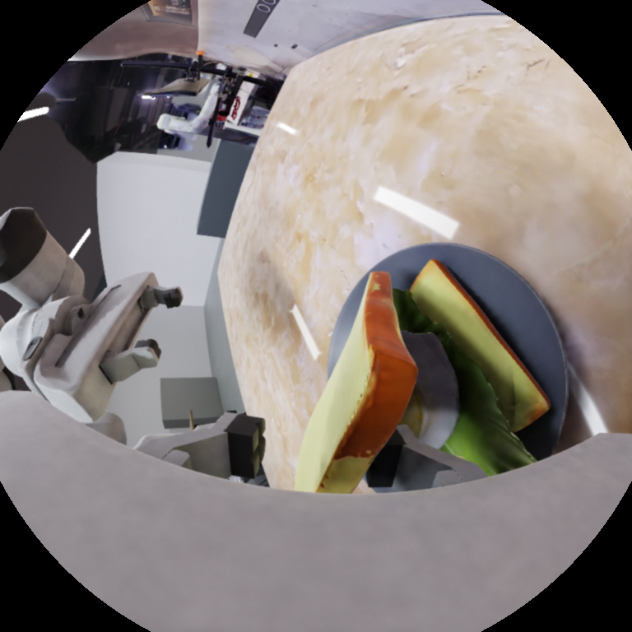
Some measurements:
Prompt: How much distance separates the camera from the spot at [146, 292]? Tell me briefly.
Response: Close to 227 millimeters.

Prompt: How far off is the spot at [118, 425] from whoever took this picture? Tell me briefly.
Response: Roughly 418 millimeters.

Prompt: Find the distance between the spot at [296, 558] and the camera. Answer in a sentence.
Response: I'd estimate 20 millimeters.

